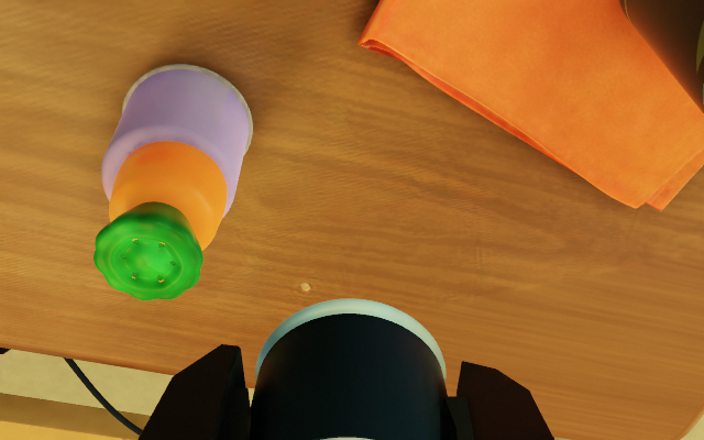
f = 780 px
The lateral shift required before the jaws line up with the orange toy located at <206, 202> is 4.5 cm left.
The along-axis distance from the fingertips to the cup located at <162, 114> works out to 14.4 cm.
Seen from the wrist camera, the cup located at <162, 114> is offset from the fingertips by 6.2 cm left.
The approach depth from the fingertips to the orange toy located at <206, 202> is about 11.3 cm.
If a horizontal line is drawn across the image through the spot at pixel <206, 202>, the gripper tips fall below it.
